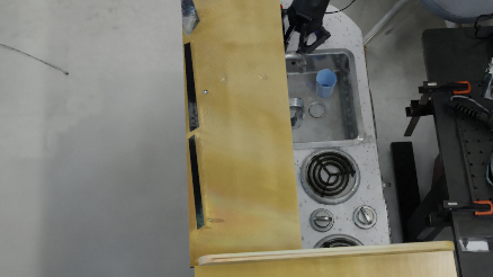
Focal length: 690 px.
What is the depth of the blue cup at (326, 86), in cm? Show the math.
Real size ≈ 7.0 cm
Opposite edges: (326, 68), (326, 97)
Apparent size = 97 - 68 = 29 px
Depth = focal length × real size / apparent size = 690 × 7.0 / 29 = 166.6 cm
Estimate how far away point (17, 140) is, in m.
2.177
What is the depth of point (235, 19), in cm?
119.3
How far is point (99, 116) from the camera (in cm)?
220.8
